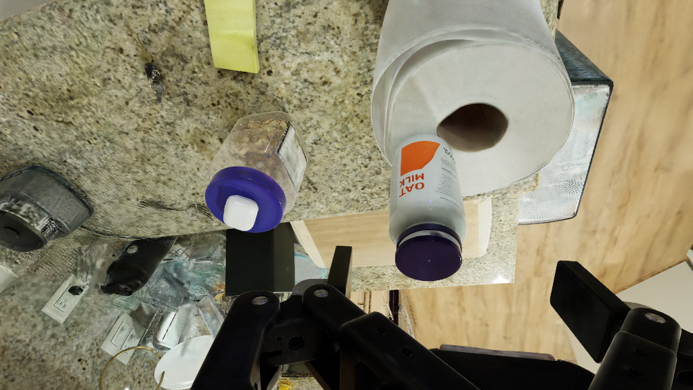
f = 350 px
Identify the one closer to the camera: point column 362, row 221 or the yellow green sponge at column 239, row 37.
The yellow green sponge at column 239, row 37.
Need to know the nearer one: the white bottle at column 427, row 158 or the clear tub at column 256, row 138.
The white bottle.
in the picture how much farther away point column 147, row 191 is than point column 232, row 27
268 mm.
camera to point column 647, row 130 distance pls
1559 mm.
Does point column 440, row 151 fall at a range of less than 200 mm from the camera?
No.
